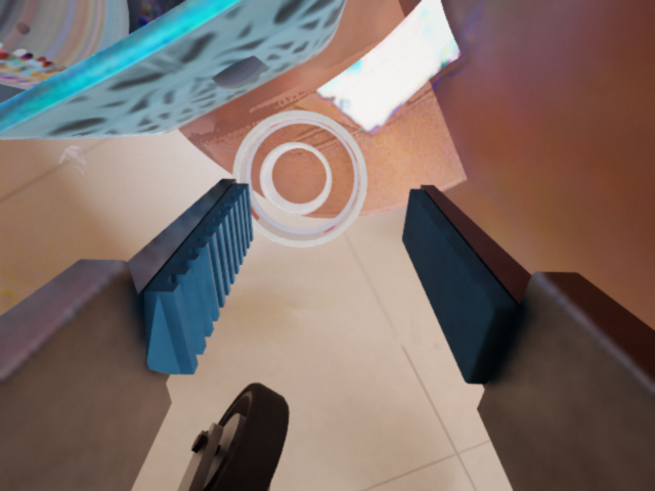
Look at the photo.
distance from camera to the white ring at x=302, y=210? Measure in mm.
207 mm
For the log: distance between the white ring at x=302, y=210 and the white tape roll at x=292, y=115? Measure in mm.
57 mm
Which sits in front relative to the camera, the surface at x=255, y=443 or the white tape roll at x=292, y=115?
the white tape roll at x=292, y=115
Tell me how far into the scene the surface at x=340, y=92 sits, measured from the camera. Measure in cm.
21.3 cm
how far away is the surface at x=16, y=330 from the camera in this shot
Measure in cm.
2.7 cm
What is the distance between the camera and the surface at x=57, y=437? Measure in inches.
1.1 in
